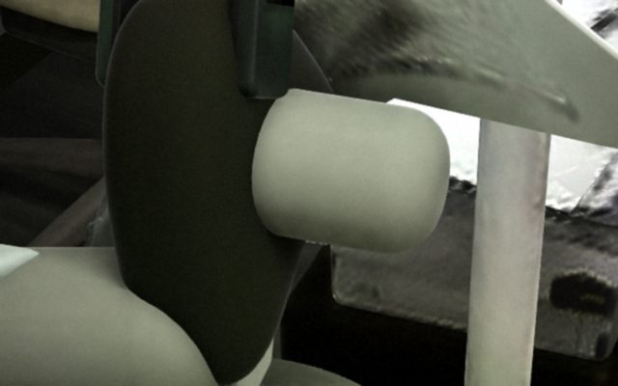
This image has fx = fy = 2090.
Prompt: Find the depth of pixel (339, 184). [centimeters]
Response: 48

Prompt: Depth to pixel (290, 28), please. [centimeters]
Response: 50

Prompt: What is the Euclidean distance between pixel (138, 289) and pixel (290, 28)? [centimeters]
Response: 7

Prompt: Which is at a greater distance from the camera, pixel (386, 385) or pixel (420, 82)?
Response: pixel (386, 385)

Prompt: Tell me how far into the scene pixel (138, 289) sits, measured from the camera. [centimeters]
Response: 50

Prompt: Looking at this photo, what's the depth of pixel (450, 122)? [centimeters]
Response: 182

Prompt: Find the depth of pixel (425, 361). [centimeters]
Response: 175

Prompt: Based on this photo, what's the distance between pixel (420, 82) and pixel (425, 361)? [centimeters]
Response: 125

